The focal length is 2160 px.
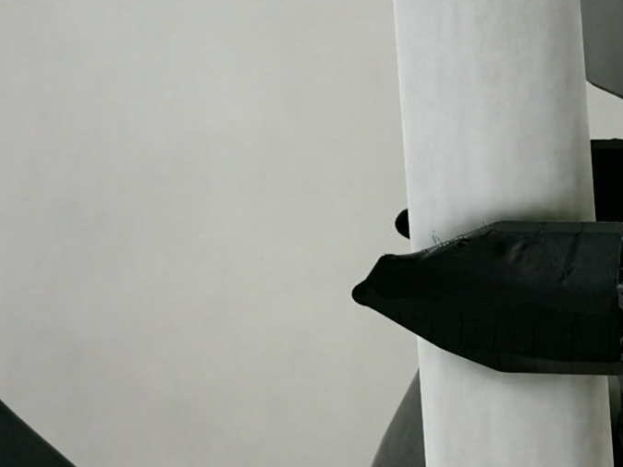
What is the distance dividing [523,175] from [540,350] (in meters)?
0.034

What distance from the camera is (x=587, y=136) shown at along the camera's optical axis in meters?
0.431

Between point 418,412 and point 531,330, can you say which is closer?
point 531,330

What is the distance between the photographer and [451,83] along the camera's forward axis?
41.6 centimetres

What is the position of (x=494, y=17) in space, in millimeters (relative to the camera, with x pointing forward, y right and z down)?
(409, 35, -41)

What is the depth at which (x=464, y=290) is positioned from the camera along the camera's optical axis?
418 mm

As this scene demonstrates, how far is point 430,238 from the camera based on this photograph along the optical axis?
17.05 inches

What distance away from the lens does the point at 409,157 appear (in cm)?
43.3

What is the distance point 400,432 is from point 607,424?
0.416 m

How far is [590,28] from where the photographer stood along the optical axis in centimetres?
72.9

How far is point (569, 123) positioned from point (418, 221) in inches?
1.46

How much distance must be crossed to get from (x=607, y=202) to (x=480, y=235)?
0.168ft

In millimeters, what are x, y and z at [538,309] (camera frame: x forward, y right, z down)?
(410, 43, 14)

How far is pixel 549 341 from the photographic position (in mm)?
412

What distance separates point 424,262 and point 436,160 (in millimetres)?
21

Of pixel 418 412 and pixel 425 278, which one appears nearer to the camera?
pixel 425 278

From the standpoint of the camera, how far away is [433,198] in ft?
1.406

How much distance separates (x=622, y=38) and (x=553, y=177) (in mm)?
300

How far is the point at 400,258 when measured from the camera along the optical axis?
42.5cm

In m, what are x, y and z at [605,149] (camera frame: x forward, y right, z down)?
(0.456, 0.062, -0.018)
